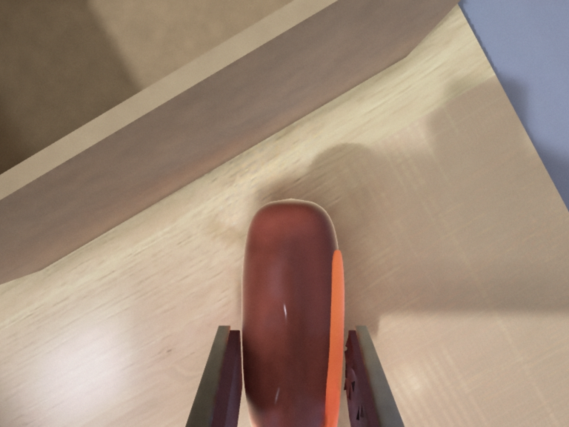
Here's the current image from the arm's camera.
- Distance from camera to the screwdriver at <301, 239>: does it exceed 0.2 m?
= no
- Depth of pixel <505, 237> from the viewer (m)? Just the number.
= 0.165
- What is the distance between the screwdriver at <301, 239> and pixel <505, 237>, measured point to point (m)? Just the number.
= 0.094
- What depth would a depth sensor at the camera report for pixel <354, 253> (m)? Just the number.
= 0.165
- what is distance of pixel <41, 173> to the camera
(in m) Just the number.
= 0.061
